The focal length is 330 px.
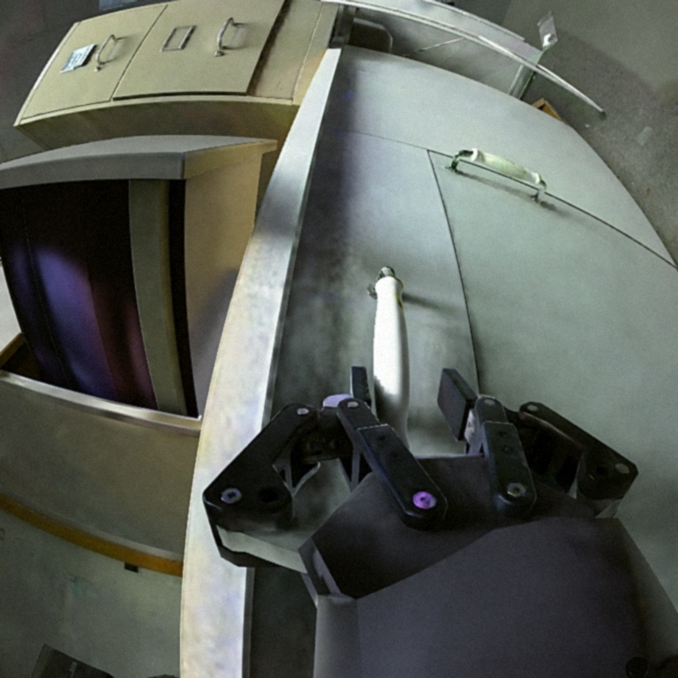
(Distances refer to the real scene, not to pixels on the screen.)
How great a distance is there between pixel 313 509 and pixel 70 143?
3.286 feet

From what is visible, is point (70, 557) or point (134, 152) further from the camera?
point (70, 557)

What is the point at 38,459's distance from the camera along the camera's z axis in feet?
1.158

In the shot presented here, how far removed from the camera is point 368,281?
0.227 m

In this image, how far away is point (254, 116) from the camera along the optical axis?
1.762ft

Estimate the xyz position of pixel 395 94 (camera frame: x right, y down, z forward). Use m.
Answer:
(0.095, -0.409, 0.448)

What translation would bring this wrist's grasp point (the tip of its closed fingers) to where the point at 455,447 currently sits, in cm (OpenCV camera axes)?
(3.5, 3.9, 0.7)

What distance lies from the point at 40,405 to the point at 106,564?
0.883 meters

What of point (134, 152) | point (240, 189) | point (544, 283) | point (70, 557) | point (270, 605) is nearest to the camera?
point (270, 605)

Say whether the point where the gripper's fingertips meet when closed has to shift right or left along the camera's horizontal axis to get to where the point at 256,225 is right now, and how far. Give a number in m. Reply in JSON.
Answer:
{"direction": "left", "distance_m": 0.088}

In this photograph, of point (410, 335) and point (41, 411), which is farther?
point (41, 411)

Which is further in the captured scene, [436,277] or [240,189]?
[240,189]

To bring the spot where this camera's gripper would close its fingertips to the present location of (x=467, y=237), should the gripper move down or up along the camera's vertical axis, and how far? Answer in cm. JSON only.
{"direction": "up", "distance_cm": 11.7}

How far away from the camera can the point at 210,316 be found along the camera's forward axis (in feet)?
1.126

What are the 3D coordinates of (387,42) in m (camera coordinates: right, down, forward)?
(0.148, -0.892, 0.713)

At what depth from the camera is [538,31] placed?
88.0 cm

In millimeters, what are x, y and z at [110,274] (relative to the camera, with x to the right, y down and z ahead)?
(-196, -56, 235)

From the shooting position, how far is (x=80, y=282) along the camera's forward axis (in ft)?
0.747

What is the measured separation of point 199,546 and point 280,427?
0.237ft

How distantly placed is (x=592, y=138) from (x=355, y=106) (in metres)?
0.971

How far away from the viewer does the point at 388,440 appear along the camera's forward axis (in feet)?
0.313

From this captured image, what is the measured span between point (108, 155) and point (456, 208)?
0.301 meters

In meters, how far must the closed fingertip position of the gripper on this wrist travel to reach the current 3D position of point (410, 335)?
0.048

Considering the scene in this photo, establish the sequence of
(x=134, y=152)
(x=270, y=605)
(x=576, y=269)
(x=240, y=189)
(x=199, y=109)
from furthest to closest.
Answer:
(x=199, y=109) > (x=240, y=189) > (x=576, y=269) > (x=134, y=152) > (x=270, y=605)

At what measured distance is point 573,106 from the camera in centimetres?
80.2

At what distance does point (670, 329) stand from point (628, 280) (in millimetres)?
108

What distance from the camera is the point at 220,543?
7.9cm
